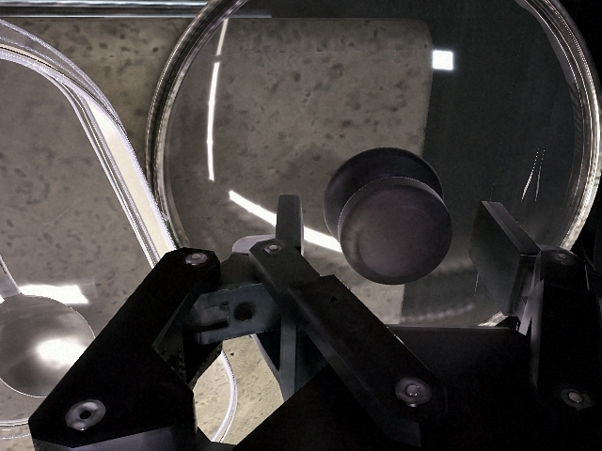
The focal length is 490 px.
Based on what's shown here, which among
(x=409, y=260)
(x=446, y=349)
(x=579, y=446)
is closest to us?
(x=579, y=446)

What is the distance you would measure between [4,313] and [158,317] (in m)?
0.132

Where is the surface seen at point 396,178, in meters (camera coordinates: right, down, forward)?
(0.033, -0.016, 0.170)

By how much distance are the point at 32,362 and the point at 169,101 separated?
132mm

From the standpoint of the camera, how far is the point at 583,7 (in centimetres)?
20.7

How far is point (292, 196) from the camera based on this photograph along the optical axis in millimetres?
161

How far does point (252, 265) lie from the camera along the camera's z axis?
0.397 ft

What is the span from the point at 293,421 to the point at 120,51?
6.38 inches

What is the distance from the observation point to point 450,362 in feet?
0.300

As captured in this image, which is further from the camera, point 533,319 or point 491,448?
point 533,319

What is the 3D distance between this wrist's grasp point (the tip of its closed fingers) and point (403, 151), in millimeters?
30

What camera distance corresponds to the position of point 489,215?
0.155m

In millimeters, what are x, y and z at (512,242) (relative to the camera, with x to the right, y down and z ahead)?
(60, 5, 138)

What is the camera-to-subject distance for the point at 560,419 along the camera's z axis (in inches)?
2.85

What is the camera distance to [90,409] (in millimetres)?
76

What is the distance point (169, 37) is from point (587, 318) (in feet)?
0.574

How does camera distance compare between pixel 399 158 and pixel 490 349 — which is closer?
pixel 490 349

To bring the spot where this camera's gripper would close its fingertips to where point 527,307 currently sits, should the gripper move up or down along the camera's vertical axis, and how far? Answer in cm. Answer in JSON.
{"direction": "down", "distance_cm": 2.3}

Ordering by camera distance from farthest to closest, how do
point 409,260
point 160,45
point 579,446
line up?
point 160,45, point 409,260, point 579,446

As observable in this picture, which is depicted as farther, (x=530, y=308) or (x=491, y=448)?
(x=530, y=308)

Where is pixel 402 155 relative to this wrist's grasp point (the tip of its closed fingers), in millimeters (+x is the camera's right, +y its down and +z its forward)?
(9, -24, 12)

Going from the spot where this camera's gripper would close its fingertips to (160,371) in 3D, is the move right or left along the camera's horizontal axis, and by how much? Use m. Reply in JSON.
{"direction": "left", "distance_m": 0.053}

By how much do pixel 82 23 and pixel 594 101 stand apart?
0.667 feet

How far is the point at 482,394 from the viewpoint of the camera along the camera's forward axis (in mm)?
84

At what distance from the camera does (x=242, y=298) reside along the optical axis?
119mm

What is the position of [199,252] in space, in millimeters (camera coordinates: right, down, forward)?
(-25, 7, 121)
